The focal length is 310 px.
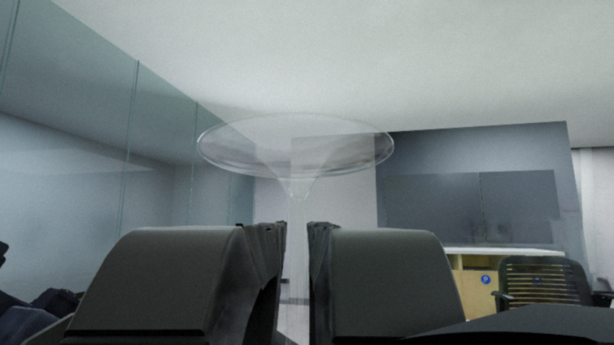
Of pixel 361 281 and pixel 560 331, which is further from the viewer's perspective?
pixel 361 281

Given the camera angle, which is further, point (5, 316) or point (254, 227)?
point (5, 316)

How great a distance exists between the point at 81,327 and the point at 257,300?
2.29 inches

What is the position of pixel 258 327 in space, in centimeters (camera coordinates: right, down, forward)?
(-1.3, 4.0, 8.1)

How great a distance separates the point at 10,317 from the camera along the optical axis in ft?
0.53

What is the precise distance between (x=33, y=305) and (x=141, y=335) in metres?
0.20

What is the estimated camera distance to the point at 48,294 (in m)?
0.17

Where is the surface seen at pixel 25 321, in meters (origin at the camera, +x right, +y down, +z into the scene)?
(-0.139, 0.074, 0.153)

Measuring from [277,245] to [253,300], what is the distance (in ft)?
0.15

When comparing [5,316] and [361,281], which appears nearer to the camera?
[361,281]

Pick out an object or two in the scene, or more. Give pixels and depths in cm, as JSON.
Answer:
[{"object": "wine glass", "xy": [241, 146], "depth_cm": 10.7}, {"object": "black seat", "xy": [500, 297], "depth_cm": 167.2}]

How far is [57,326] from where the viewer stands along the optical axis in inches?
4.66

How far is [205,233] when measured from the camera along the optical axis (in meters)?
0.05

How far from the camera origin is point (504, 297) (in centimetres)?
155.6

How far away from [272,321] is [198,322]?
0.05 meters

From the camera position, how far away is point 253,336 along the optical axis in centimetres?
7.9

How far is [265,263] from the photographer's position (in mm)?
79

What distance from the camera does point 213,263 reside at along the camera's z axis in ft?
0.14
